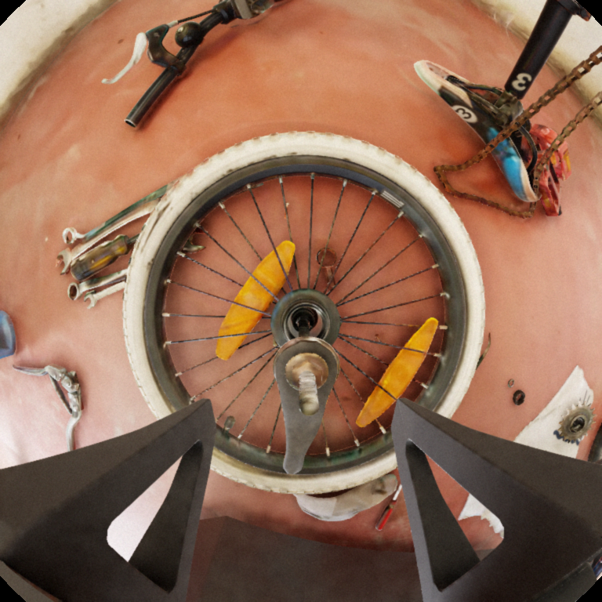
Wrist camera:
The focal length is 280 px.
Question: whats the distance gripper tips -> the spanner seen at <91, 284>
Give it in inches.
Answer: Distance from the claw tips to the spanner seen at <91, 284> is estimated at 13.2 inches.

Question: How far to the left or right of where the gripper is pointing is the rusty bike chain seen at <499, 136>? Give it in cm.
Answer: Measured sideways from the fingers, the position of the rusty bike chain seen at <499, 136> is 22.4 centimetres to the right.

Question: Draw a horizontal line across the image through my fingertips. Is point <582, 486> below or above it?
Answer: Point <582, 486> appears below the fingertips in the image.

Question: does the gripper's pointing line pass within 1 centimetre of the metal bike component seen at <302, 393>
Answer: No

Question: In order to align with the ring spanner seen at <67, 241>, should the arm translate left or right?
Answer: For alignment with the ring spanner seen at <67, 241>, the direction of travel is left.

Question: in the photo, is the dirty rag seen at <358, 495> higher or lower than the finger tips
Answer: In the photo, the dirty rag seen at <358, 495> appears lower than the finger tips.

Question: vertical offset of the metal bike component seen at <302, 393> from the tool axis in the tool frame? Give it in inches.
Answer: The up/down offset of the metal bike component seen at <302, 393> from the tool axis, in gripper coordinates, is 0.8 inches down.

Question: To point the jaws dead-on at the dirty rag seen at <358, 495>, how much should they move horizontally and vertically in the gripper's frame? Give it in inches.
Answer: The alignment correction needed for the dirty rag seen at <358, 495> in the gripper's frame is 2.6 inches to the right and 9.3 inches down.

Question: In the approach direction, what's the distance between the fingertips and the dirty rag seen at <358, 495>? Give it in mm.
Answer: For the fingertips to be even with the dirty rag seen at <358, 495>, the arm must advance 118 millimetres.

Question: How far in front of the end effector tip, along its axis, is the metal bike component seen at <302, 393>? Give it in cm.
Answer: Depth-wise, along the approach, the metal bike component seen at <302, 393> lies in front of the fingers by 4.1 centimetres.

